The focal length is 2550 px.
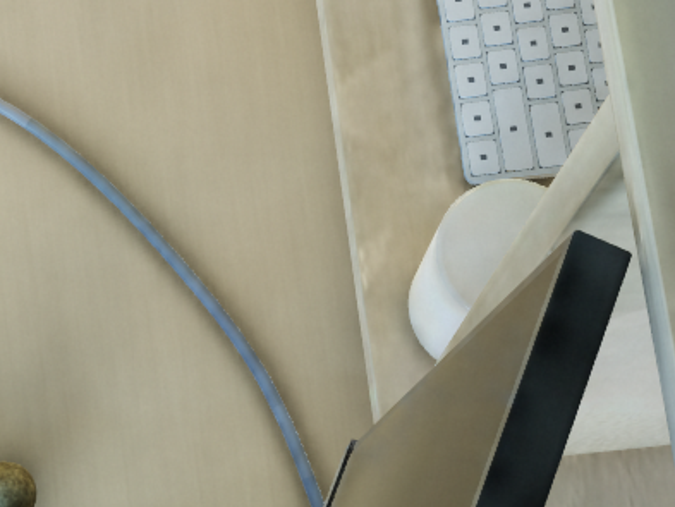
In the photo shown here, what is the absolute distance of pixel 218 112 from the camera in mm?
1188

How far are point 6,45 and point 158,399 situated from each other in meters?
0.184

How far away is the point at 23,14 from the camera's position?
1192 millimetres

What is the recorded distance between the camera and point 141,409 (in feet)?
3.754

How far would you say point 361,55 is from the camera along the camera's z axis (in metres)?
1.183

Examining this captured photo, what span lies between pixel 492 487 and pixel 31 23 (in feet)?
1.928

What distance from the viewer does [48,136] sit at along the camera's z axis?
1.169 meters

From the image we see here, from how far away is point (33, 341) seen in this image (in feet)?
3.767

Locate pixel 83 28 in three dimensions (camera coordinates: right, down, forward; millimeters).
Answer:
(-119, -106, 1193)

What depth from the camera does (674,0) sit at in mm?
694

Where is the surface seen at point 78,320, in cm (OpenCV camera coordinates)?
(-11.8, 3.0, 115.3)

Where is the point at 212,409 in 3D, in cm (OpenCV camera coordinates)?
(-5.7, 7.1, 114.7)

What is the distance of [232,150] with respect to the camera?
46.58 inches

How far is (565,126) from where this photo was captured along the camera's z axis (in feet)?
3.856

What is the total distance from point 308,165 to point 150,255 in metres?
0.086
